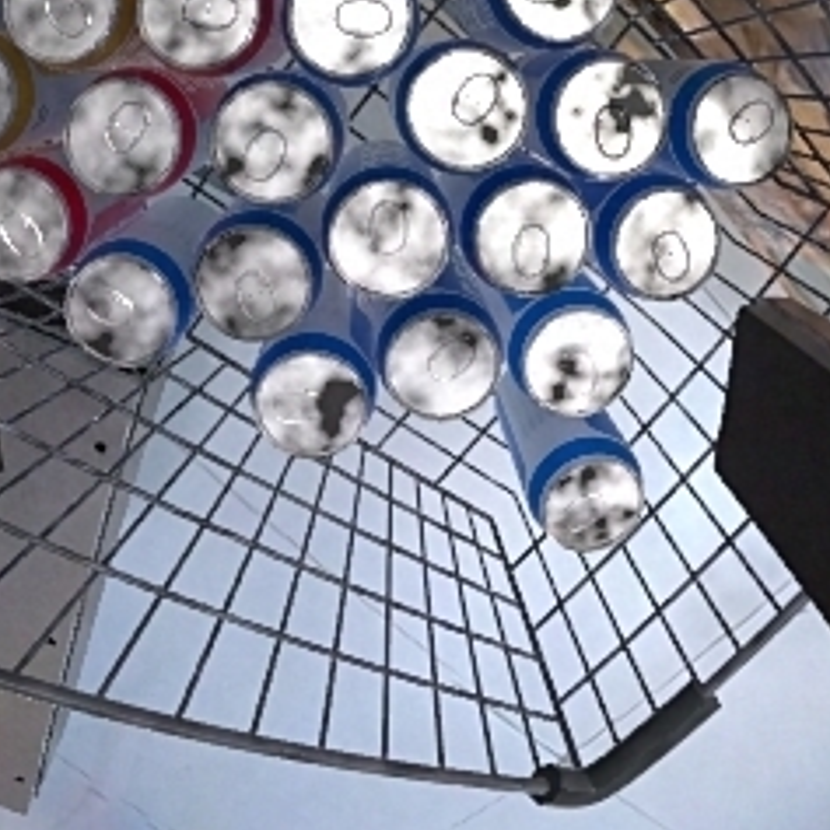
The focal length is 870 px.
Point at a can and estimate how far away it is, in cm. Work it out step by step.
Position in the image: (113, 302)
Endpoints: (107, 238), (192, 323)
Apparent span = sqrt((192 - 107)^2 + (323 - 238)^2) = 120 px
Actual span: about 5.9 cm
Depth = focal length * actual span / apparent span = 870 * 5.9 / 120 = 42.8 cm
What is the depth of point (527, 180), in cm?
38.4
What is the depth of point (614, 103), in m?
0.373
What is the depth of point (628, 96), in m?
0.371
